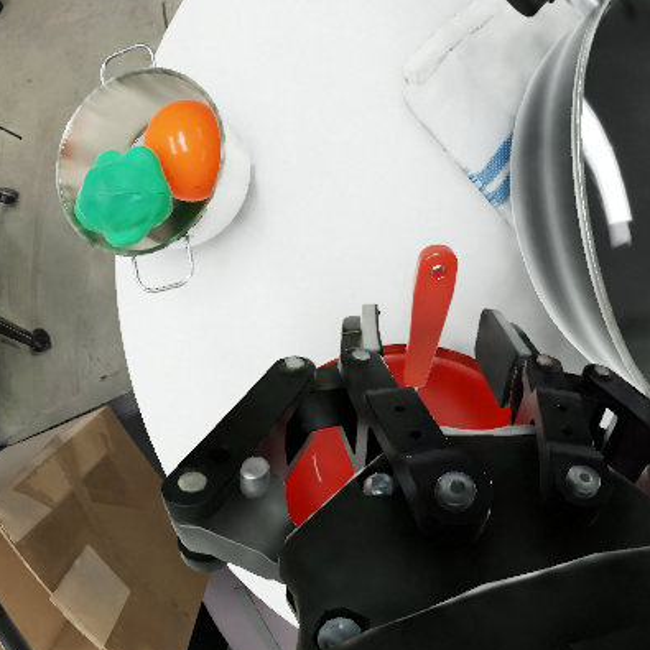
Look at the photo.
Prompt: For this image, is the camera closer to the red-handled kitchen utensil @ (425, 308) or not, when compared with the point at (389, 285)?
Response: Yep.

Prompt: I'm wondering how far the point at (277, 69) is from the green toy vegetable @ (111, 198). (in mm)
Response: The vector from the green toy vegetable @ (111, 198) to the point at (277, 69) has a length of 132 mm.

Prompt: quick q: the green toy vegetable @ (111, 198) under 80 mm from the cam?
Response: Nope.

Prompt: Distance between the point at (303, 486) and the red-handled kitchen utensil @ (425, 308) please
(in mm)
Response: The point at (303, 486) and the red-handled kitchen utensil @ (425, 308) are 147 mm apart.

